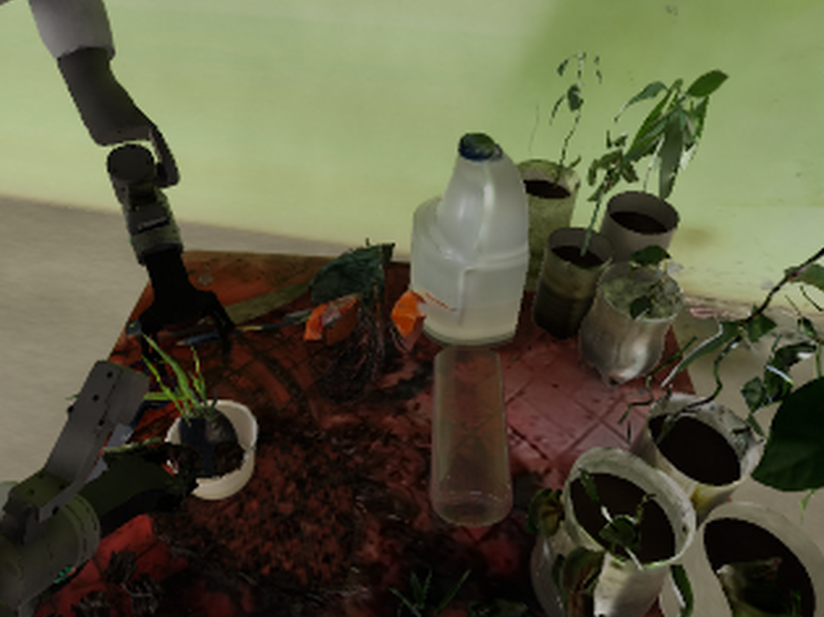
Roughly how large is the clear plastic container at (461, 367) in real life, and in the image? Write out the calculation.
Real size: about 20.2 cm
Edges: (470, 345), (470, 525)
Size in the image = 525 - 345 = 180 px
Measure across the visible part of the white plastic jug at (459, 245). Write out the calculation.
Real size: about 14.9 cm
Edges: (411, 245), (527, 245)
Size in the image = 527 - 411 = 116 px
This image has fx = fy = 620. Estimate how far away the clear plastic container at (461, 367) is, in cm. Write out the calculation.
Distance = focal length * real size / size in the image = 620 * 20.2 / 180 = 69.6 cm
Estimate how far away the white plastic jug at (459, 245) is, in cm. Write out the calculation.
Distance = focal length * real size / size in the image = 620 * 14.9 / 116 = 79.6 cm
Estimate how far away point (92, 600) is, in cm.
60.9
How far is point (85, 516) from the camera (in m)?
0.492
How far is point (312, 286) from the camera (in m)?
0.951
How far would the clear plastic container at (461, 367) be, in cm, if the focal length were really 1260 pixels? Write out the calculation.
Distance = focal length * real size / size in the image = 1260 * 20.2 / 180 = 141.4 cm
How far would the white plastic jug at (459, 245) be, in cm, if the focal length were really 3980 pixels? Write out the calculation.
Distance = focal length * real size / size in the image = 3980 * 14.9 / 116 = 511.2 cm
